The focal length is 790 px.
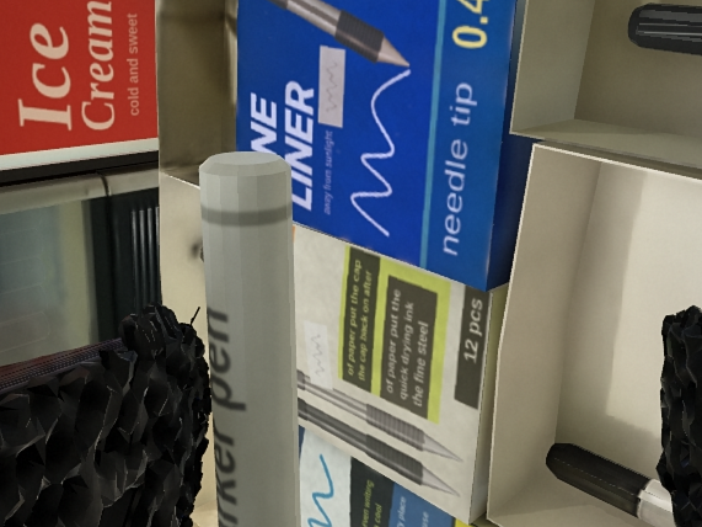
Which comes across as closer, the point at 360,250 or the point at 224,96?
the point at 360,250

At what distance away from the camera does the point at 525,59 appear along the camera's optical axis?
170 mm

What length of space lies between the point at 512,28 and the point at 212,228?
0.371 feet

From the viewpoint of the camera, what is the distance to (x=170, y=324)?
86mm

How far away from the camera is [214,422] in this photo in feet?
0.303

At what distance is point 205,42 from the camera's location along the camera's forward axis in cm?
28.2

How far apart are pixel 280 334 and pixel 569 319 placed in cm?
13.9

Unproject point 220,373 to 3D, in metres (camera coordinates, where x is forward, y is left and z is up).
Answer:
(0.089, 0.014, -0.012)

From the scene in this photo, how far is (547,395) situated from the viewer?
8.33 inches

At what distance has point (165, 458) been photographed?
0.085m

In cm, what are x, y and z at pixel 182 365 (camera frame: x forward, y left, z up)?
(8.7, 1.8, -1.1)

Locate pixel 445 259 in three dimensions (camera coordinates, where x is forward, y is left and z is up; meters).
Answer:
(0.201, -0.024, 0.001)

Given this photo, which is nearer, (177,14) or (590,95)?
(590,95)

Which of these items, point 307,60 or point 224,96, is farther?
point 224,96

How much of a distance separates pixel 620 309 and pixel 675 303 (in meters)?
0.015

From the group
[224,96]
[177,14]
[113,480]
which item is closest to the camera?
[113,480]

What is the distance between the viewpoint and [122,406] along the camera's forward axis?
7.3 centimetres

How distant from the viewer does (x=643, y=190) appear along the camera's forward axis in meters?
0.188

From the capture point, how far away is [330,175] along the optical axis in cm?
22.4

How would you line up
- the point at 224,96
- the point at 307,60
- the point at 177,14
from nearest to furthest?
the point at 307,60
the point at 177,14
the point at 224,96

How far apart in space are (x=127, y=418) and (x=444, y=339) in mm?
143

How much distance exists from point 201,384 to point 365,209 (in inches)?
4.97

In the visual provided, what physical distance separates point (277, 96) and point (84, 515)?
0.597 feet
